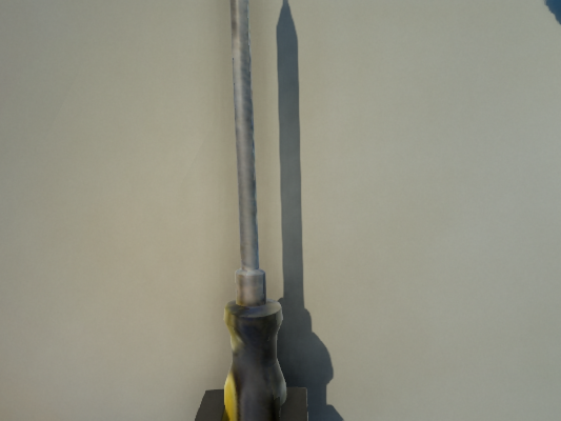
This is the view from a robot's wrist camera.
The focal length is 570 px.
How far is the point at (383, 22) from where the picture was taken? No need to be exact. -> 15 cm.
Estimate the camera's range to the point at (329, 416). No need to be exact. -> 16 cm.
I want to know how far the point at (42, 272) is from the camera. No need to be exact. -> 16 cm.
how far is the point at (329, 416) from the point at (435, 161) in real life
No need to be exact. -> 8 cm.
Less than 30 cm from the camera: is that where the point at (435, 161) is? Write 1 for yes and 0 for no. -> 1
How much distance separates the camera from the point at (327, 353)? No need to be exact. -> 16 cm.
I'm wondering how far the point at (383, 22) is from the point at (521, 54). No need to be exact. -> 4 cm.
